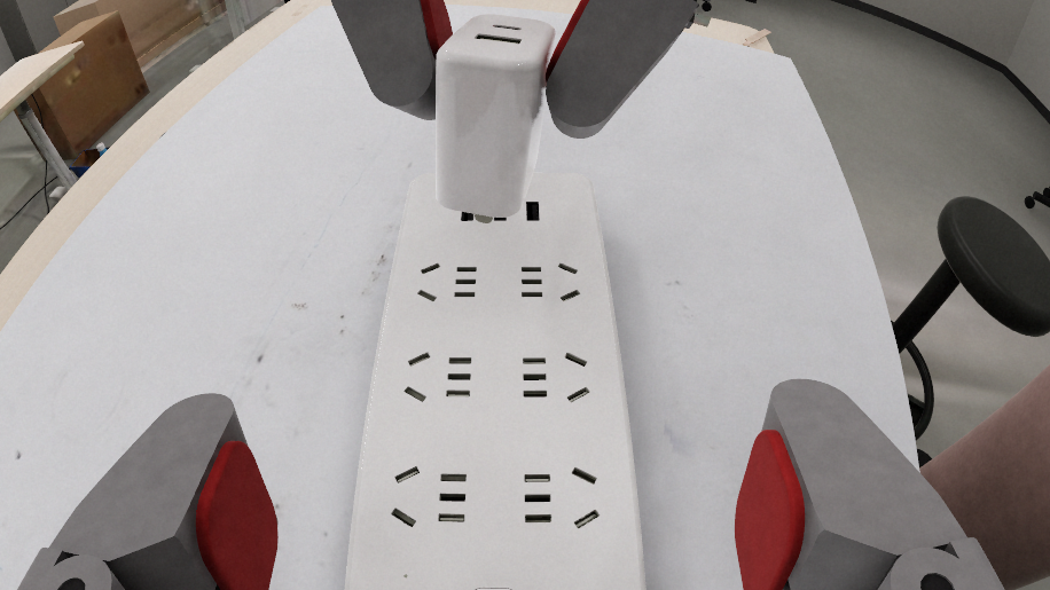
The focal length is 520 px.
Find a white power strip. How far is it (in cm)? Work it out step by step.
Pixel: (508, 407)
Edges: (358, 463), (633, 461)
Apparent span = √((633 − 358)² + (463 − 461)²) = 275 px
Real span ≈ 8.5 cm
Depth = focal length × real span ÷ apparent span = 520 × 8.5 ÷ 275 = 16.1 cm
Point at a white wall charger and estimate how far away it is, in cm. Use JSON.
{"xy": [483, 115], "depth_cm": 13.0}
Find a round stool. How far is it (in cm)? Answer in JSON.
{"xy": [1019, 289], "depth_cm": 48.8}
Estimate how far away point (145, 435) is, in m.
0.088
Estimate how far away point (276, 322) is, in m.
0.222
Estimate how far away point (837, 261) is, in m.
0.249
